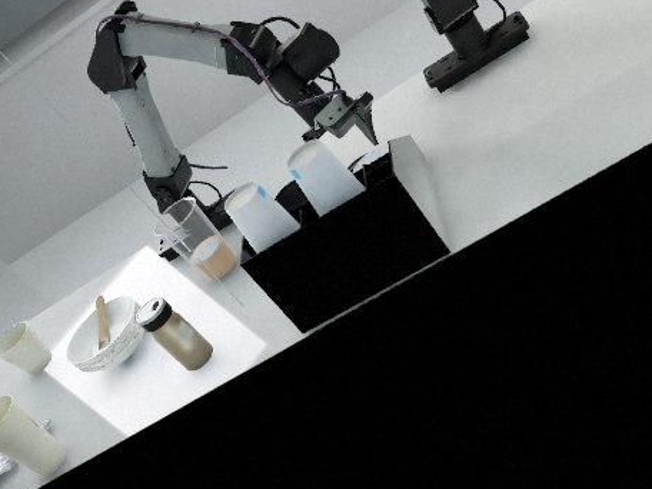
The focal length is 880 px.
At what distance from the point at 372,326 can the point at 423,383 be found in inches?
5.71

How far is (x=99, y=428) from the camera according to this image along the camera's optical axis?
4.794ft

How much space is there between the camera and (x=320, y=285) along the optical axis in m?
1.256

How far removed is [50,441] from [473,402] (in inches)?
27.14

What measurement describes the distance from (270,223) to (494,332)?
37.5 cm

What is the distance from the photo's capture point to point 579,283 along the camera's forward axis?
4.170 ft

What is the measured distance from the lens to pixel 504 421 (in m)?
1.420

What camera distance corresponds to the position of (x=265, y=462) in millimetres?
1439

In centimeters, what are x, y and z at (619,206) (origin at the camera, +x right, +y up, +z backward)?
(40.0, 5.2, -120.0)

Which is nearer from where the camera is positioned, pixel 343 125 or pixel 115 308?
pixel 343 125

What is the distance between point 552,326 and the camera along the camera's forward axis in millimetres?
1314

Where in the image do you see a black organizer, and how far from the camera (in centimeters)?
(385, 252), 122.8 centimeters

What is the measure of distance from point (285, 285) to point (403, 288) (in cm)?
16.9

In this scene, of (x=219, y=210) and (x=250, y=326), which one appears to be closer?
(x=250, y=326)

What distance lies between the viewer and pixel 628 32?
1.364m

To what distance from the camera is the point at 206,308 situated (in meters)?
1.533

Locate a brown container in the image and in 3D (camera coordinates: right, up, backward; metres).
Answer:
(192, 345), at (-0.209, -0.158, -1.387)

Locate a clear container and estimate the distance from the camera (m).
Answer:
(178,219), 1.588 m

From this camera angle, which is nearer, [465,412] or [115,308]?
[465,412]

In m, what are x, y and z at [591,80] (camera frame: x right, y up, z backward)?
(0.399, 0.246, -1.331)
